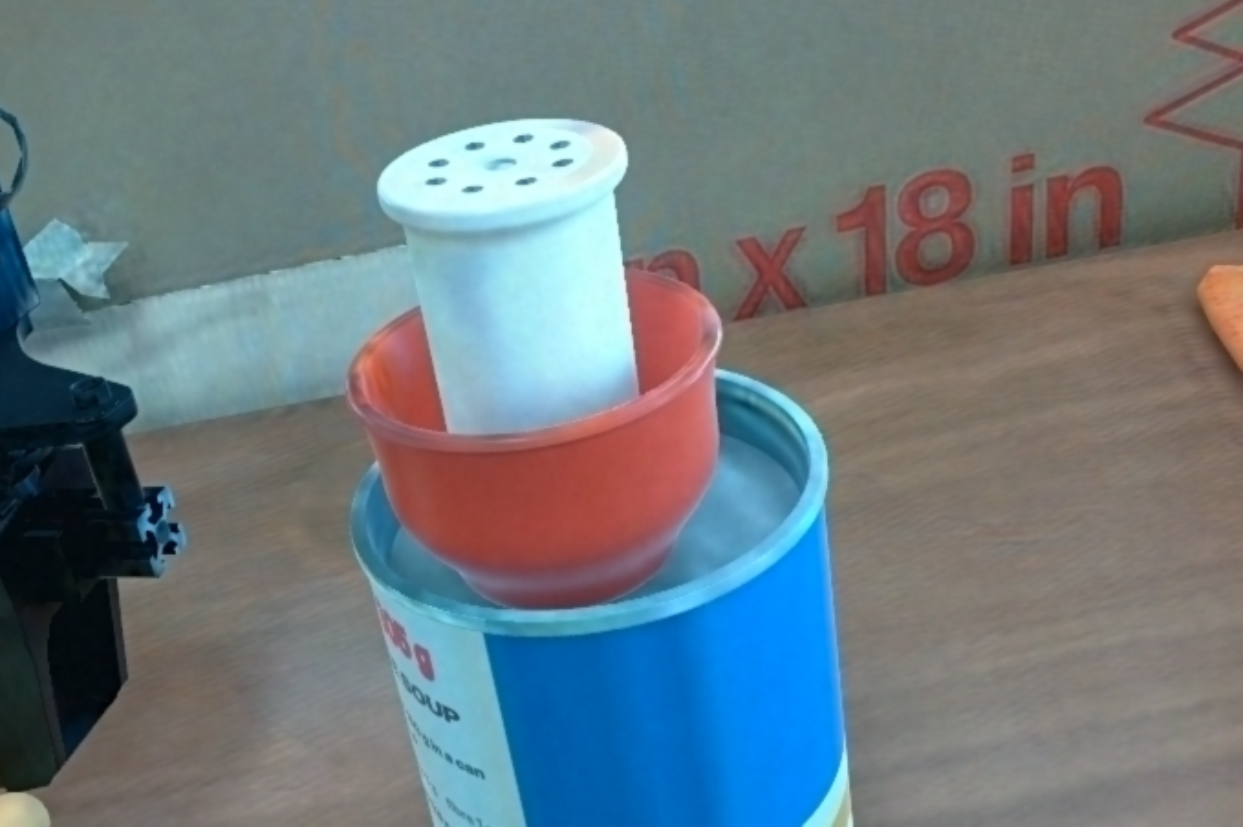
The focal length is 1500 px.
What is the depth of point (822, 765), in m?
0.203
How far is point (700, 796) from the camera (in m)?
0.189
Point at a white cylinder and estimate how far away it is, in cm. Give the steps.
Position in the image: (489, 235)
Endpoints: (419, 295), (620, 255)
Span in the image = √((620 − 419)² + (295 − 255)²) = 205 px
Real span ≈ 2.4 cm
Depth = focal length × real span ÷ span in the image = 1500 × 2.4 ÷ 205 = 17.6 cm
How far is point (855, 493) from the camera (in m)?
0.329
